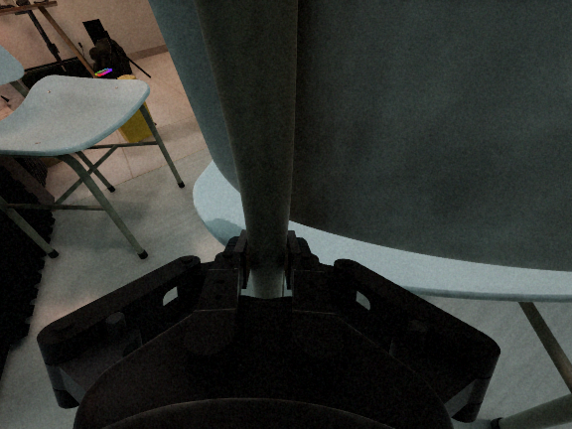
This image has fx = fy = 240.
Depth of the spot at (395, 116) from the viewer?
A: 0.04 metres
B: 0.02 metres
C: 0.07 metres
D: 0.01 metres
C: 0.07 metres
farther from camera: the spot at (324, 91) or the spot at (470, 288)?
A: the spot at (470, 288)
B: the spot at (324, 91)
A: the spot at (470, 288)
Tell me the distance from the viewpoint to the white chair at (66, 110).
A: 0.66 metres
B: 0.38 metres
A: 0.66 metres
